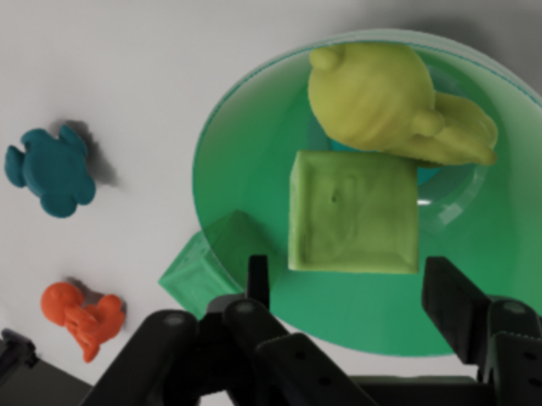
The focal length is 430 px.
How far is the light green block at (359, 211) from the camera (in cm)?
19.3
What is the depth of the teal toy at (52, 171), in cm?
28.9
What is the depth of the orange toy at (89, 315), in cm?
43.0
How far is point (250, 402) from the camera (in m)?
0.115
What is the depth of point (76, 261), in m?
0.423
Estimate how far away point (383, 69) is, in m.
0.142
